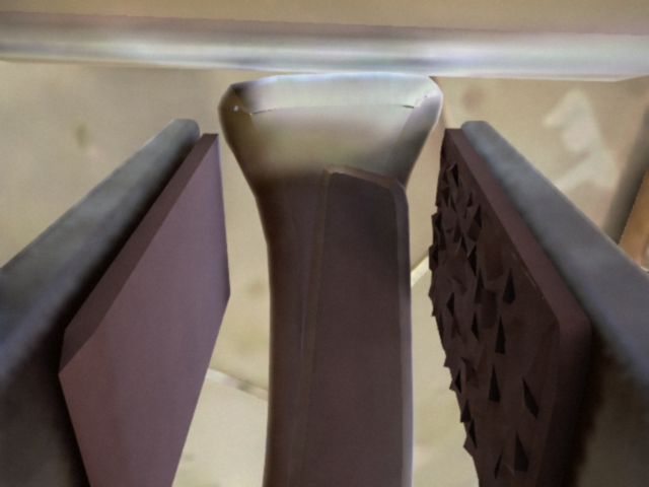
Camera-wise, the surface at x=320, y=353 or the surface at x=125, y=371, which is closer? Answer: The surface at x=125, y=371.
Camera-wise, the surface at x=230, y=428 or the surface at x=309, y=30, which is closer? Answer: The surface at x=309, y=30.
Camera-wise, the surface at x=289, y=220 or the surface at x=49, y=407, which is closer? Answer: The surface at x=49, y=407.
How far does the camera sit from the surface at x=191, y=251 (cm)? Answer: Approx. 6.7 cm.
